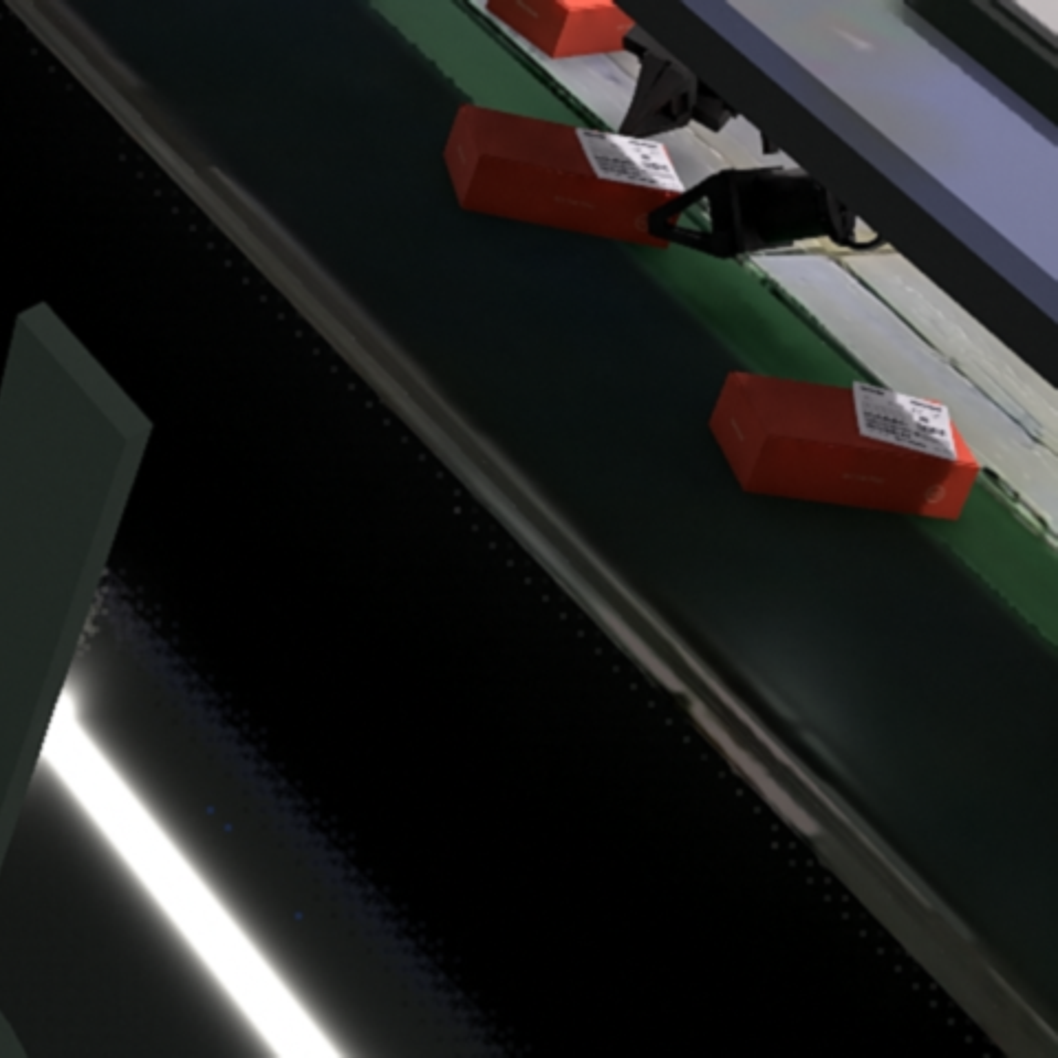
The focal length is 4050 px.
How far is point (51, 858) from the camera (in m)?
2.35
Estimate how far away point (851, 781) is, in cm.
269.9
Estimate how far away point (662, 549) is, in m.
2.88
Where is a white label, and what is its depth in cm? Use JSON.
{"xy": [629, 155], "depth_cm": 329.8}
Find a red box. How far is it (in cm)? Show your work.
Position in the image: (765, 470)
Opposite edges: (710, 420), (958, 513)
Span in the image = √((958 - 710)² + (513 - 420)²) = 265 px
Physical span ≈ 19.9 cm
Distance = focal length × physical span / span in the image = 4050 × 19.9 / 265 = 304.1 cm
